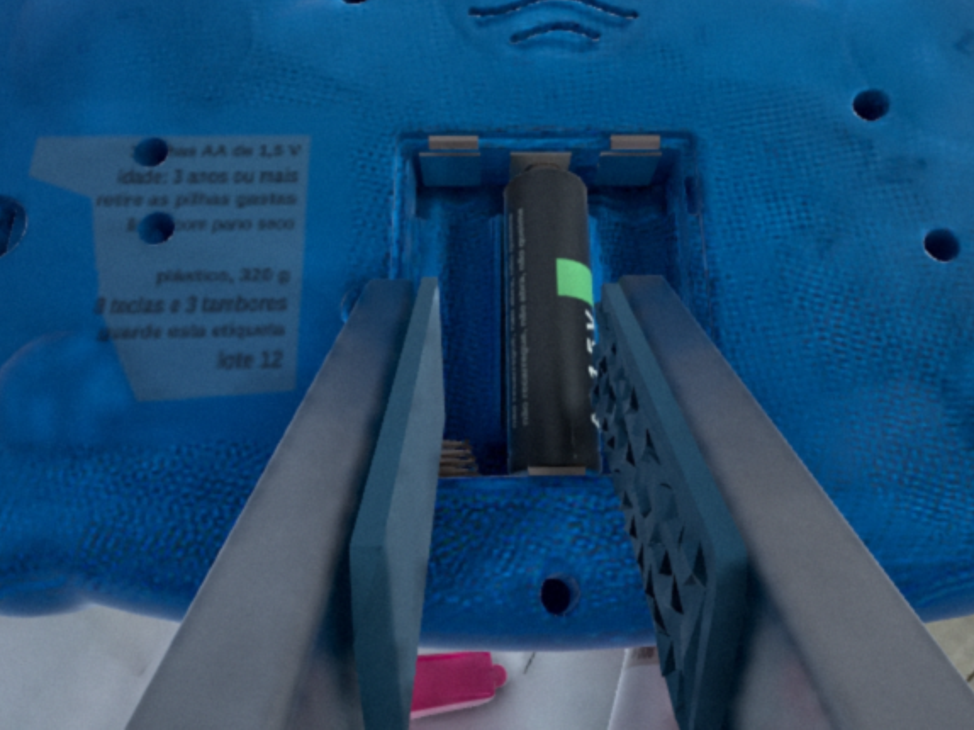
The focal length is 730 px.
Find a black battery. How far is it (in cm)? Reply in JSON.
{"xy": [547, 297], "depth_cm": 11.2}
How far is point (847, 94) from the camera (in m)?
0.124
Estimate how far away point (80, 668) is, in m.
0.358
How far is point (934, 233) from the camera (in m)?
0.118
